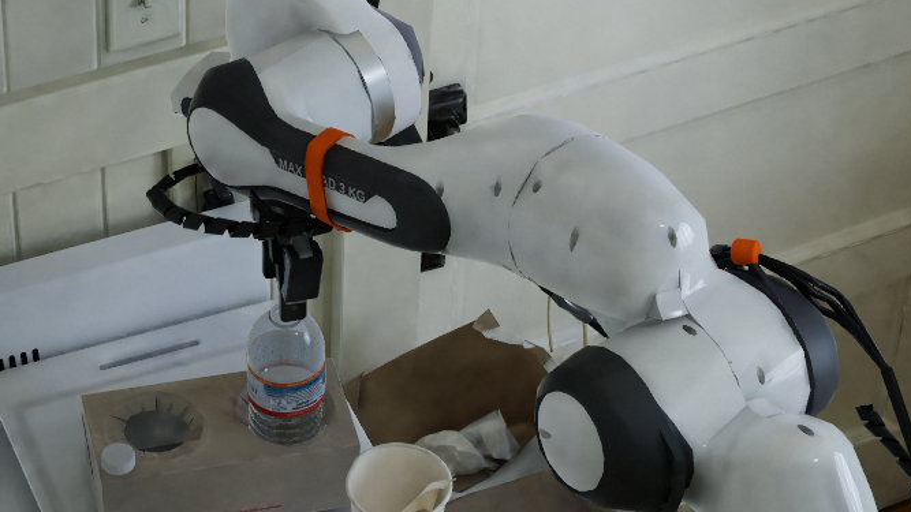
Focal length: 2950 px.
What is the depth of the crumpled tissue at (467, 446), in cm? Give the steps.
True size ≈ 4.0 cm
Edge pixels: (461, 430), (475, 468)
Apparent size = sqrt((475 - 461)^2 + (468 - 430)^2) = 40 px
Distance from the camera = focal length * true size / apparent size = 2950 * 4.0 / 40 = 295.0 cm
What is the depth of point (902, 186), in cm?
345.9
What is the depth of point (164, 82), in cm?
260.4
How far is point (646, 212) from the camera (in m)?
1.916
